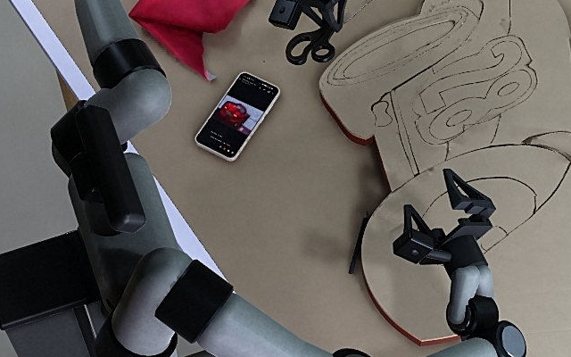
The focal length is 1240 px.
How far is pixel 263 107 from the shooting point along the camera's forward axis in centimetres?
209.9

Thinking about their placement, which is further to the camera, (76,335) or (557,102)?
(557,102)

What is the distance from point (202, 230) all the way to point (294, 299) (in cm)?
19.0

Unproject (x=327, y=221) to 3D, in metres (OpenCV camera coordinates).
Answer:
(0.068, 0.069, 2.005)

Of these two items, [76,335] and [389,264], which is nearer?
[76,335]

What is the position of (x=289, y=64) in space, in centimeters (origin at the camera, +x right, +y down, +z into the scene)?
(0.6, -19.6, 215.5)

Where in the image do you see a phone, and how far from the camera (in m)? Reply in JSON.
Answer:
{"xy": [243, 92], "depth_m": 2.114}

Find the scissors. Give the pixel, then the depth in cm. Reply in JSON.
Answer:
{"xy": [323, 38], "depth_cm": 202.1}

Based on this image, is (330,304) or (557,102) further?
(557,102)

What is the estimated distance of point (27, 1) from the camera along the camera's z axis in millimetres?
2221

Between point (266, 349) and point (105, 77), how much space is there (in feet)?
1.51

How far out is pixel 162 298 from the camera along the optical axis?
4.870 ft

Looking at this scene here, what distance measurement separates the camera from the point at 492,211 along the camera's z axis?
5.858ft

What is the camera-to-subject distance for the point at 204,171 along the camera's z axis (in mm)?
2049

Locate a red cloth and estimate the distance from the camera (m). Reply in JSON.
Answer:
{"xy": [169, 18], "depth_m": 2.171}

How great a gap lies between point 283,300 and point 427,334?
227 mm

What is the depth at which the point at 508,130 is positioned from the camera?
2.06m

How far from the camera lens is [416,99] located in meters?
2.09

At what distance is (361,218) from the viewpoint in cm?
200.9

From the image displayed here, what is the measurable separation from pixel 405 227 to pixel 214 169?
0.37 meters
